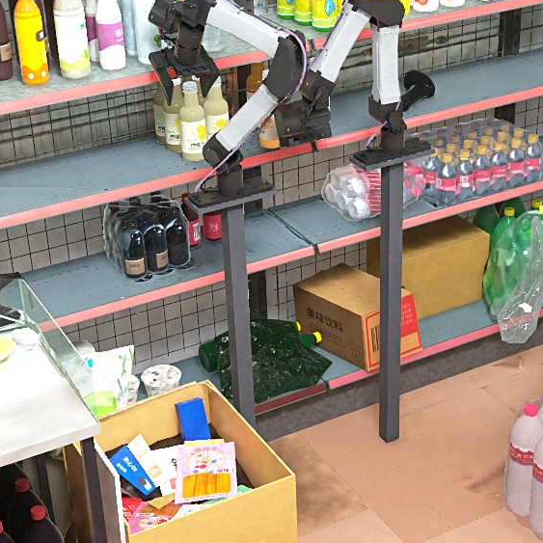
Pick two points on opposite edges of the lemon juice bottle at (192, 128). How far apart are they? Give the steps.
Actual size ≈ 18.2 cm
Endpoints: (190, 90), (195, 160)
Size in pixels = √((195 - 190)² + (160 - 90)²) = 70 px
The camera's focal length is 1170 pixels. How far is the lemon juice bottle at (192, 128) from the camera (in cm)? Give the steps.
Depth = focal length · actual size / size in pixels = 1170 · 18.2 / 70 = 304.2 cm
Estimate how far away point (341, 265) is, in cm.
359.8
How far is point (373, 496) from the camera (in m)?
3.17
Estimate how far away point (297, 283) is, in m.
3.53
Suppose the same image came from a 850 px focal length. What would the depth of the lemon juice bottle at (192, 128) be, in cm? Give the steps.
Depth = focal length · actual size / size in pixels = 850 · 18.2 / 70 = 221.0 cm
